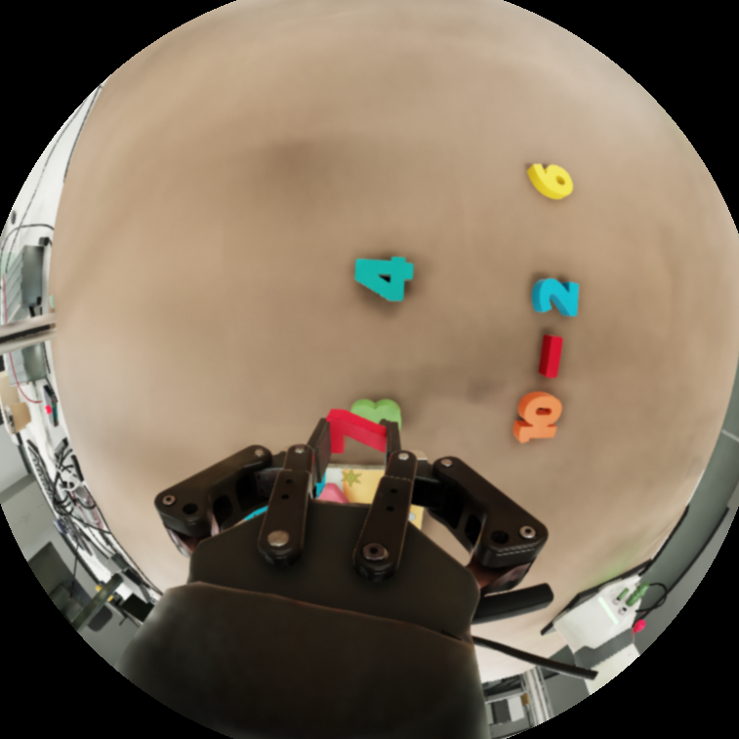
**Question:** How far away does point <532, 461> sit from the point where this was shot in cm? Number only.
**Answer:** 20.5

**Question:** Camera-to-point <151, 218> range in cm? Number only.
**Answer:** 17.4

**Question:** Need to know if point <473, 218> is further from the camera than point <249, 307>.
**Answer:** No.

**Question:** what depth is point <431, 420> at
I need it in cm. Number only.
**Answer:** 20.1

